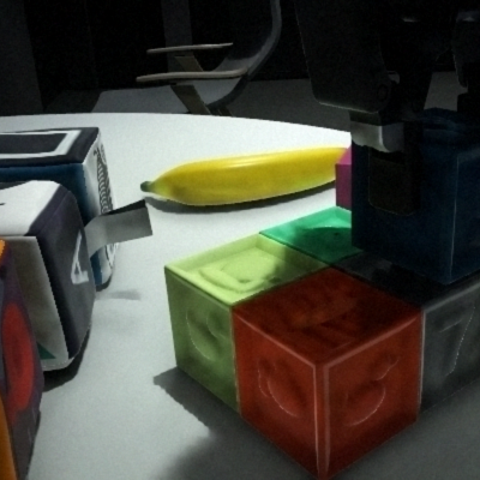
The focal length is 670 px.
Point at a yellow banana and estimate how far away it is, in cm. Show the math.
Pixel: (238, 187)
Endpoints: (242, 156), (247, 201)
Apparent span = √((247 - 242)² + (201 - 156)²) = 45 px
Physical span ≈ 3.5 cm
Distance from the camera = focal length × physical span / apparent span = 670 × 3.5 / 45 = 52.1 cm
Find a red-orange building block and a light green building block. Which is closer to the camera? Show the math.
Red-orange building block: at (318, 365), depth ≈ 22.8 cm
Light green building block: at (202, 319), depth ≈ 29.6 cm
Depths: 22.8 < 29.6
Answer: red-orange building block
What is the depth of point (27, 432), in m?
0.251
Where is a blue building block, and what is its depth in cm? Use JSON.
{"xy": [467, 214], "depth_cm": 25.9}
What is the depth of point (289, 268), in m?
0.304
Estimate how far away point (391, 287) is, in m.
0.285
